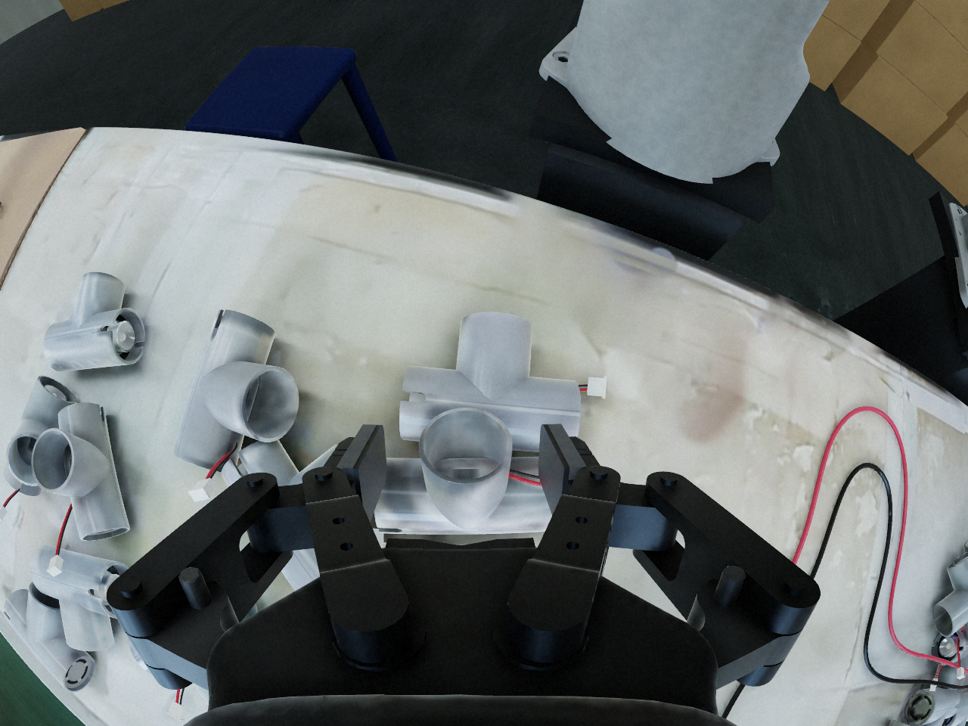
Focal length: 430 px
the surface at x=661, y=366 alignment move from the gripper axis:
Right by 10.3 centimetres, up by 1.5 centimetres.
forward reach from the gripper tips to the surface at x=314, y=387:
5.7 centimetres.
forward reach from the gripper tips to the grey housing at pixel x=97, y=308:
5.2 centimetres.
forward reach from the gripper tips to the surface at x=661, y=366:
6.2 centimetres.
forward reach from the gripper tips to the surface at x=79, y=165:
15.9 centimetres.
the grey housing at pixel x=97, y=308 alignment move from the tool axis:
Left by 21.8 centimetres, up by 5.6 centimetres.
